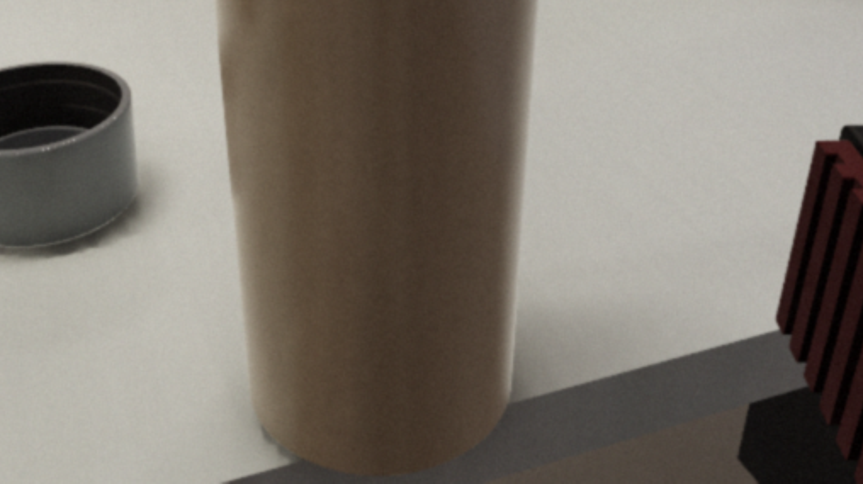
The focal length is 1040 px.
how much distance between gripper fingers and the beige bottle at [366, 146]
It measures 5.2 cm.

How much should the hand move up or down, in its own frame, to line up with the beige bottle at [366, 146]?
Move 2.5 cm down.

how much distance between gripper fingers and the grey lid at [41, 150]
It measures 16.5 cm.

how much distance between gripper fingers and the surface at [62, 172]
It measures 16.8 cm.

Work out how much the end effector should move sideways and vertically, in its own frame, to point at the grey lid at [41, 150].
You'd move 8.3 cm left and 7.2 cm down.

